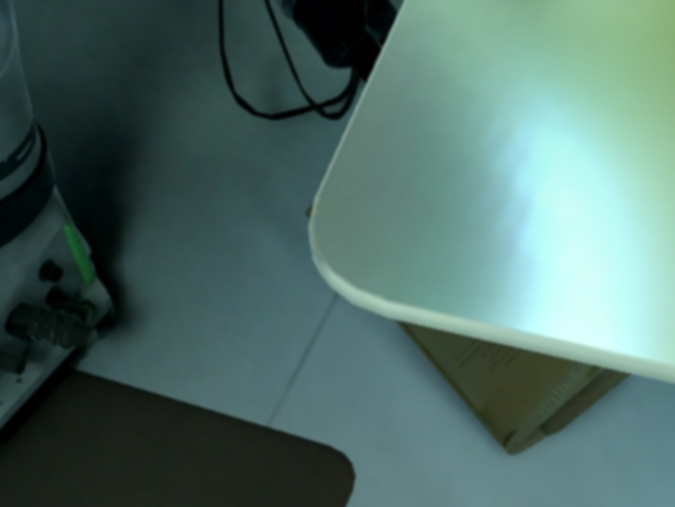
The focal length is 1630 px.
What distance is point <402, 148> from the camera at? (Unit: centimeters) About 75.6cm from the camera.
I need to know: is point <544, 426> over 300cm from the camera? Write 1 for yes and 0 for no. 0
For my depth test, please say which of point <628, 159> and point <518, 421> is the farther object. Point <518, 421>, I'd say.
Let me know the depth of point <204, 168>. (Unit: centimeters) Estimated at 141.2cm.
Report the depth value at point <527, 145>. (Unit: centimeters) 75.3cm from the camera.
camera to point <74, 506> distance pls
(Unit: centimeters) Around 119.5cm.
